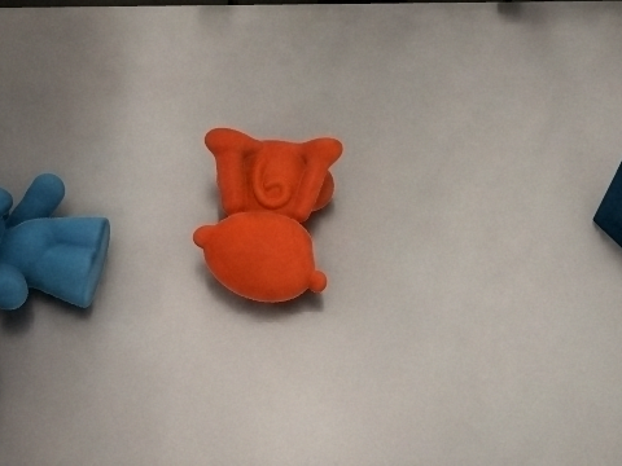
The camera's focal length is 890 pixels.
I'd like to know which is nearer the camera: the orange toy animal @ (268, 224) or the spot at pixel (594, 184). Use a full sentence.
From the camera's viewpoint, the closer of the orange toy animal @ (268, 224) and the spot at pixel (594, 184) is the orange toy animal @ (268, 224).
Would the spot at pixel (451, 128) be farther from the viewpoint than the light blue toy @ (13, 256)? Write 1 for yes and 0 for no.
1
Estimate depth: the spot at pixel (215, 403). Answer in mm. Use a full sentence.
The scene depth at the spot at pixel (215, 403) is 393 mm.
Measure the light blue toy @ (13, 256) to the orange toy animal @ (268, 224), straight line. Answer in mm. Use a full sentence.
The 3D distance between the light blue toy @ (13, 256) and the orange toy animal @ (268, 224) comes to 116 mm.
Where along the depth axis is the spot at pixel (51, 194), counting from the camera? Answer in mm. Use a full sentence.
The spot at pixel (51, 194) is at a depth of 423 mm.
